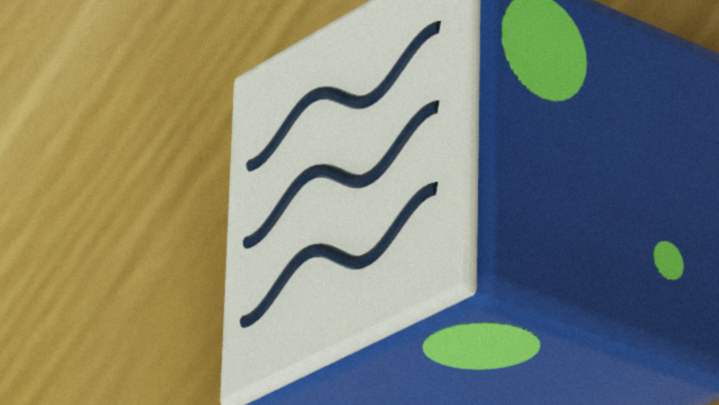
[request] What's the z-distance of point (607, 210) from the camera?
[reply] Depth: 0.536 m.
[request] What's the 3D distance the puzzle cube at pixel (494, 160) to point (327, 209)?
[reply] They're about 0.031 m apart.
[request] which one is more distant point (242, 257) or point (195, 210)
[reply] Point (195, 210) is more distant.
[request] How far into the scene is point (284, 103), counting from the camera?
[reply] The depth is 0.560 m.
[request] Could you estimate how far point (583, 350) is from the camera?
[reply] Point (583, 350) sits about 0.530 m away.
[request] Estimate how far point (583, 350) lies from point (242, 257) in the physical scene.
[reply] Looks like 0.057 m.
[request] how far is it point (442, 130) to point (195, 210)
[reply] It comes to 0.155 m.
[request] From where this photo was taken, how far away is the puzzle cube at pixel (494, 160)?
[reply] Around 0.523 m.
